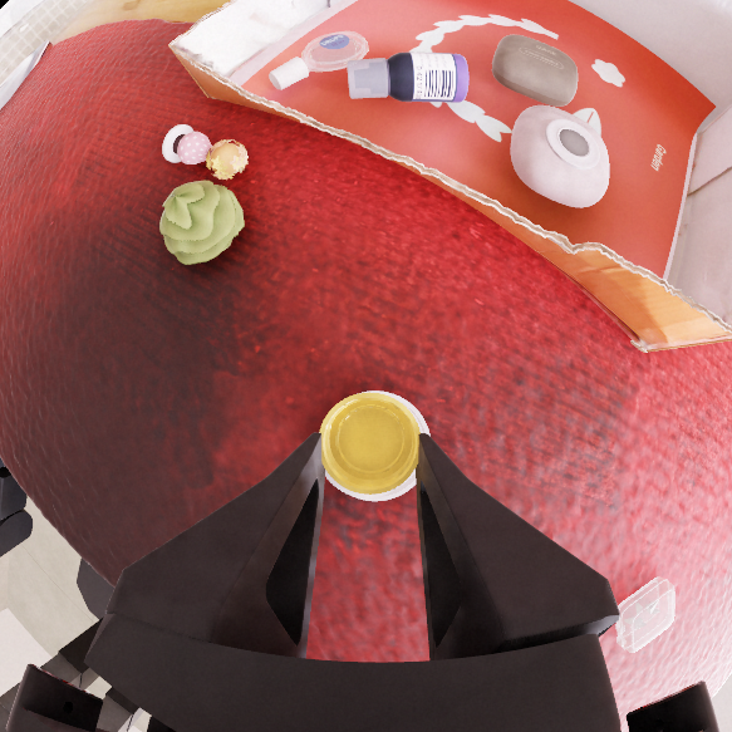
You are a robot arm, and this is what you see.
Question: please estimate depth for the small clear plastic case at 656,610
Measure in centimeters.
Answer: 11.4 cm

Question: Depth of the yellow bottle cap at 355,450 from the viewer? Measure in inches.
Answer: 4.7 in

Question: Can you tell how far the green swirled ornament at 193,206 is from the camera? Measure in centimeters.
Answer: 12.3 cm

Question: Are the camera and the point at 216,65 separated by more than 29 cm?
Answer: No

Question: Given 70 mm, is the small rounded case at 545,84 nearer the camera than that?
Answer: No

